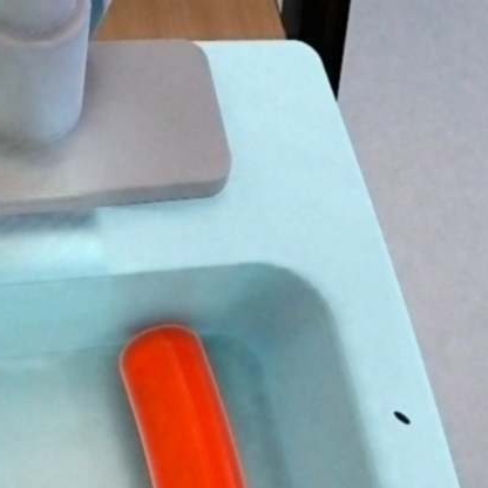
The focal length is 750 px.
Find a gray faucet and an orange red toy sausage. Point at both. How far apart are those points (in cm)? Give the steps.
Gray faucet: at (178, 124), depth ≈ 20.9 cm
Orange red toy sausage: at (195, 452), depth ≈ 21.6 cm
Difference across the image ≈ 9.2 cm
Depth difference = 21.6 − 20.9 = 0.7 cm
Total distance = √(difference across the image² + depth difference²) = √(9.2² + 0.7²) = 9.2 cm
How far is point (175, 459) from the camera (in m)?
0.216
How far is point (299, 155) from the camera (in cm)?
22.3
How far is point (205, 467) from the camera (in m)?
0.215
